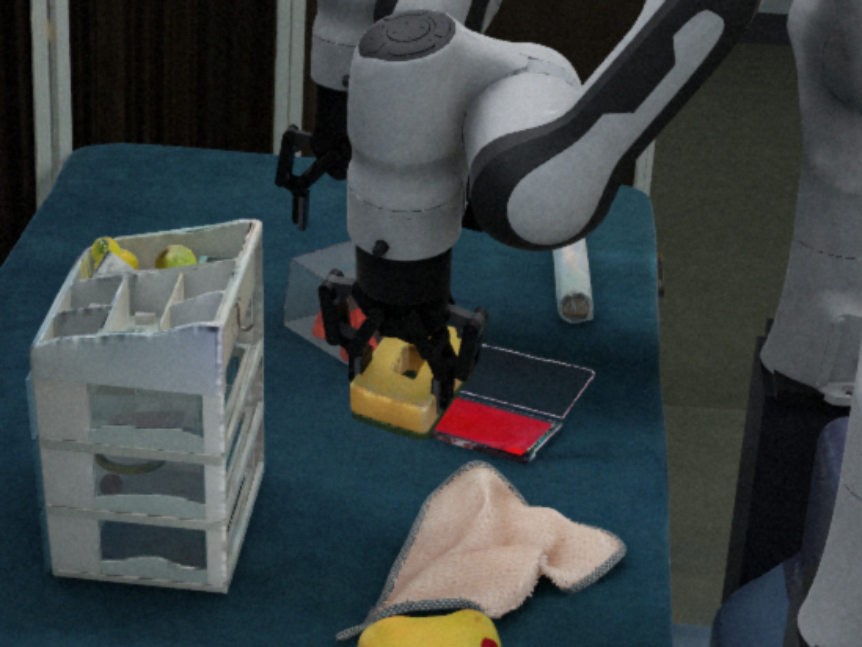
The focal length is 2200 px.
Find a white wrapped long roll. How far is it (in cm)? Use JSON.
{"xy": [580, 294], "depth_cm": 228.8}
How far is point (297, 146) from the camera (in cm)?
218.3
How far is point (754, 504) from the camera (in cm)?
224.0
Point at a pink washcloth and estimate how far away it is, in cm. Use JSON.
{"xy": [562, 550], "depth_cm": 186.6}
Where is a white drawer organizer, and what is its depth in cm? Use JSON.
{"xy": [132, 515], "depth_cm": 176.4}
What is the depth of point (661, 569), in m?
1.871
